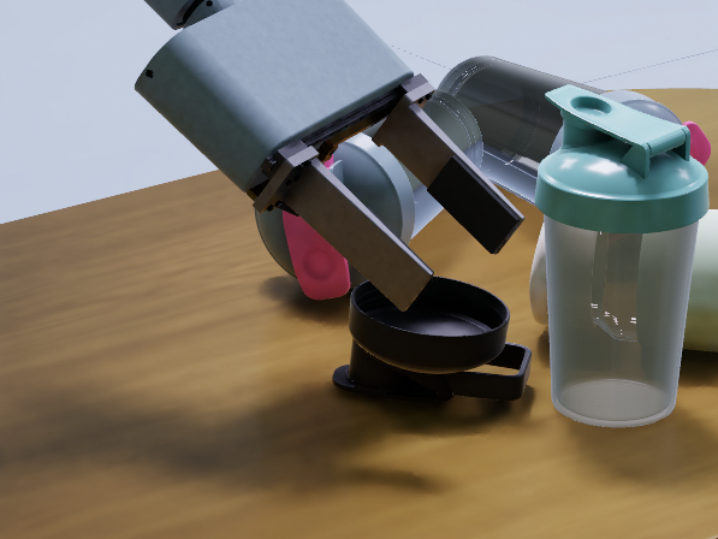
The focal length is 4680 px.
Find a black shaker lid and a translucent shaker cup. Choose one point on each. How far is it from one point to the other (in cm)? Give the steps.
Black shaker lid: pixel (393, 361), depth ≈ 255.3 cm
Translucent shaker cup: pixel (633, 337), depth ≈ 253.4 cm
Difference across the image ≈ 13.1 cm
Depth difference = 255.3 - 253.4 = 1.9 cm
Straight-line distance = √(difference across the image² + depth difference²) = √(13.1² + 1.9²) = 13.2 cm
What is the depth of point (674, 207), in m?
2.505
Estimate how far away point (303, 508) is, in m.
2.443
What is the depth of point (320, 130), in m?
2.514
